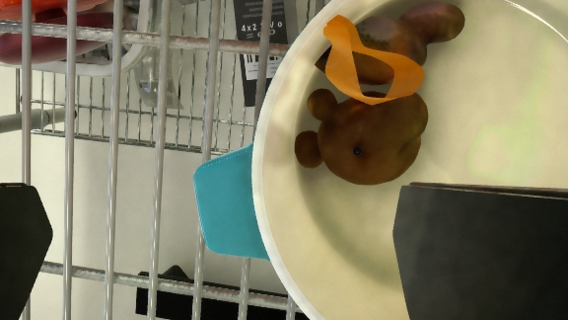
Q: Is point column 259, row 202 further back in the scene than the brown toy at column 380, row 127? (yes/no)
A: no
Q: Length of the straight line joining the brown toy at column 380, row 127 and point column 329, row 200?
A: about 4.4 cm
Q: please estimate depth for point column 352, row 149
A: about 18.8 cm
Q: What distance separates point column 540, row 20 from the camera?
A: about 19.6 cm
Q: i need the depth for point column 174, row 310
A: about 95.0 cm
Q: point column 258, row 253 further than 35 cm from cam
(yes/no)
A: no
